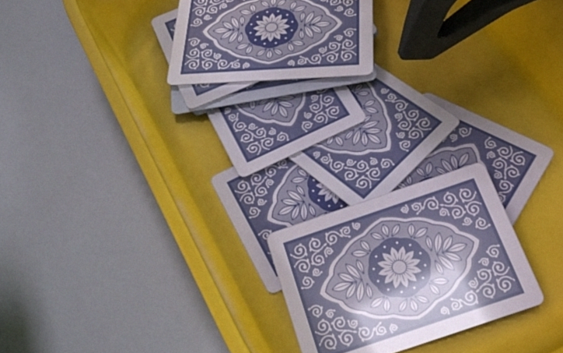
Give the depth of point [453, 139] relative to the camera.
306 mm
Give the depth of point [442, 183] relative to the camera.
289 mm
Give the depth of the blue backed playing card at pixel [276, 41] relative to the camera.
328 mm
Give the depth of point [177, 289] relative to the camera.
296 mm
